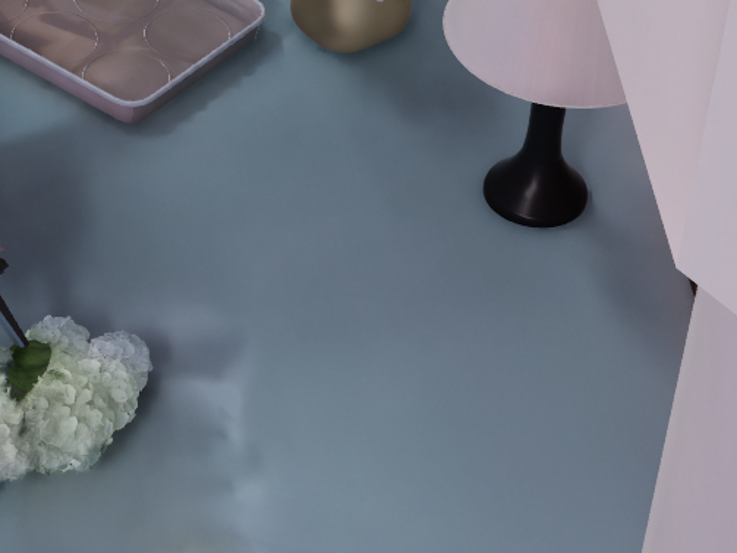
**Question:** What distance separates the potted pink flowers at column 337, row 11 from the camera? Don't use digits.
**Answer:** Nine feet

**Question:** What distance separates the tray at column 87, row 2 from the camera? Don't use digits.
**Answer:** Ten feet

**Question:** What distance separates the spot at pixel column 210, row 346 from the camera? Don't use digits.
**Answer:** Eight feet

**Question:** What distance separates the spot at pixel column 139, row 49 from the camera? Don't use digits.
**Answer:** Ten feet

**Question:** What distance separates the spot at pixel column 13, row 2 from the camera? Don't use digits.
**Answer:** Ten feet

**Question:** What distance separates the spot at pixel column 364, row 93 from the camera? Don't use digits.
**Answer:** Nine feet

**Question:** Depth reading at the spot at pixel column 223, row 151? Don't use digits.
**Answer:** Nine feet

